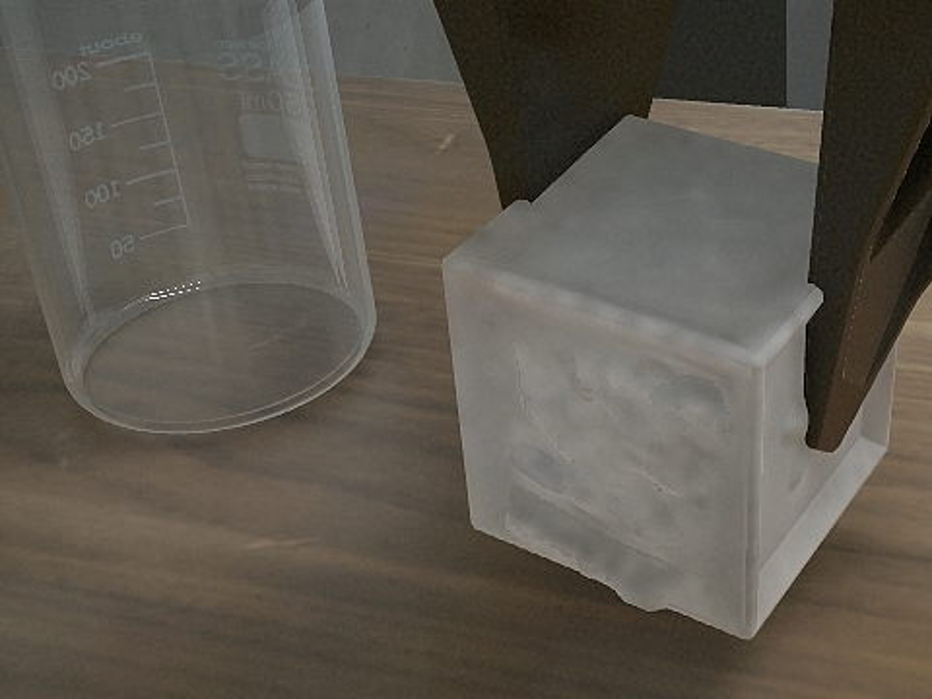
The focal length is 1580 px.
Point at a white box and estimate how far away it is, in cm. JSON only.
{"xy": [637, 402], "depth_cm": 22.3}
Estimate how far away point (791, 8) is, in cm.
69.3
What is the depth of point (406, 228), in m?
0.41
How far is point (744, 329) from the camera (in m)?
0.22
